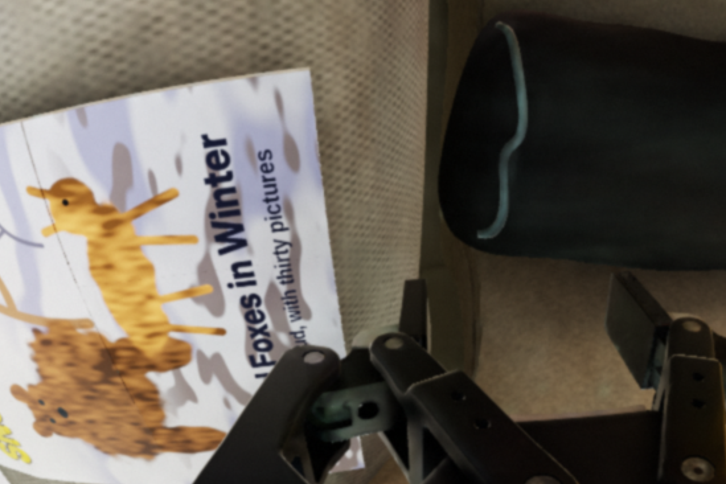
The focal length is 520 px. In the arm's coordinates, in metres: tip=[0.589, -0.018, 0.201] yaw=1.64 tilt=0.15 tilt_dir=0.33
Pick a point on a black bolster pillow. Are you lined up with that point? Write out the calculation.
Black bolster pillow: pixel (648, 128)
Spot straight below the gripper: (469, 164)
Gap right in the picture ≈ 0.096 m
Gap up in the picture ≈ 0.025 m
Picture right, in the arm's axes = (cos(yaw), sin(yaw)) = (cos(1.64), sin(1.64)) = (-0.069, 0.998)
Picture up, in the arm's axes = (-sin(yaw), cos(yaw)) = (-0.998, -0.069)
Move = gap right × picture right + gap up × picture up = 0.096 × (-0.069, 0.998) + 0.025 × (-0.998, -0.069) = (-0.032, 0.094) m
Goal = tip + move = (0.589, -0.018) + (-0.032, 0.094) = (0.557, 0.076) m
Length of the move = √((-0.032)² + 0.094²) = 0.099 m
Lined up (within 0.02 m)? 0.099 ≥ 0.02, so no
